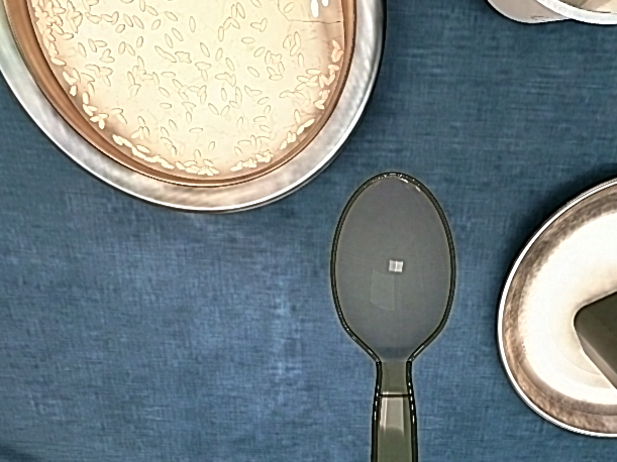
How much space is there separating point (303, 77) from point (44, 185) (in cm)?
13.2

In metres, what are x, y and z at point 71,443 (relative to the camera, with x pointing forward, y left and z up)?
(0.284, 0.128, -0.120)

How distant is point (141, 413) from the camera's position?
274 millimetres

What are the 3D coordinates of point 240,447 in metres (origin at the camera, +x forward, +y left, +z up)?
(0.271, 0.036, -0.123)

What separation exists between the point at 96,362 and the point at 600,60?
279 mm

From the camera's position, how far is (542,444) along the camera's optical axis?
24.5cm

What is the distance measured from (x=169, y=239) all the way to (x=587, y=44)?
20.4cm

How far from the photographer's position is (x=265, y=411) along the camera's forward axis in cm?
26.3

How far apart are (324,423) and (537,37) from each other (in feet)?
0.70

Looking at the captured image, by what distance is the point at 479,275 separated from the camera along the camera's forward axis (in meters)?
0.23

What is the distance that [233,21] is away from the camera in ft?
0.65

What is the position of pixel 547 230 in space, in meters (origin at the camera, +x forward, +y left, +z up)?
(0.212, -0.111, -0.001)

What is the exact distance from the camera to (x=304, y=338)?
0.821 feet

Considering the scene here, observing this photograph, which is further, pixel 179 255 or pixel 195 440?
pixel 195 440

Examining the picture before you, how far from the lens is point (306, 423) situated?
0.859 ft

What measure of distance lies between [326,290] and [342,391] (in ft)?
0.19

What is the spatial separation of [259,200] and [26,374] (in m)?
0.17

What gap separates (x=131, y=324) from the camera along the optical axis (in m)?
0.26

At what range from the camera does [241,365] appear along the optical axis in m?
0.26
